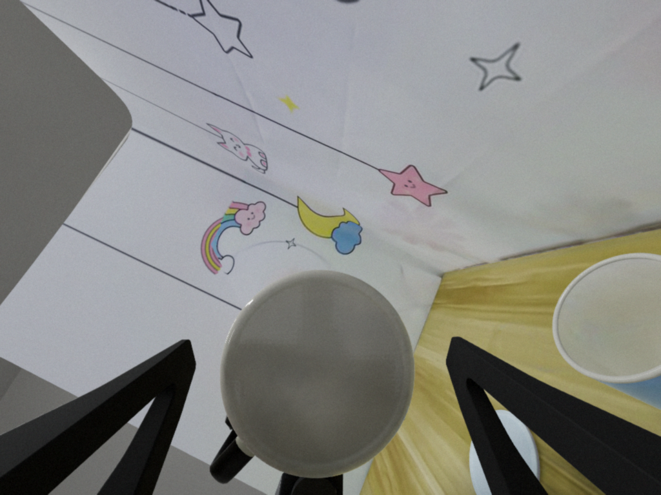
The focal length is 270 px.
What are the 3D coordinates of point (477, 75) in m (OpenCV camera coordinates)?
(0.115, -0.135, 0.214)

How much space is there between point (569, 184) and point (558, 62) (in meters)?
0.128

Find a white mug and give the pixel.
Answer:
(351,394)

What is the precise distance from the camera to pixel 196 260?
2.213 ft

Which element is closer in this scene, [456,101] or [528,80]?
[528,80]

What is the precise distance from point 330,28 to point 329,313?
24.4 cm

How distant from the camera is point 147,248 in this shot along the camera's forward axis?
2.218 feet

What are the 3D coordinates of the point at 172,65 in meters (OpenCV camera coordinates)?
(-0.239, -0.276, 0.415)

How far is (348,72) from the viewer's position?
0.876 ft

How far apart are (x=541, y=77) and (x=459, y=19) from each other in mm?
72

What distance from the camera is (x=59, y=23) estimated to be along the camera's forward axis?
45.9 cm

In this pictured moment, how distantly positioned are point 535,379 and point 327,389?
2.92 inches

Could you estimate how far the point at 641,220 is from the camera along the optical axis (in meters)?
0.258

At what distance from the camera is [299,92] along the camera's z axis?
0.333 metres

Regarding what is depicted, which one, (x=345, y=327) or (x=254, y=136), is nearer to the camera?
(x=345, y=327)

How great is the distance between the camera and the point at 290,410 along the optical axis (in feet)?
0.371

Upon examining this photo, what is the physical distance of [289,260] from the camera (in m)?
0.670

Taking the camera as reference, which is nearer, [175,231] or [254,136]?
[254,136]
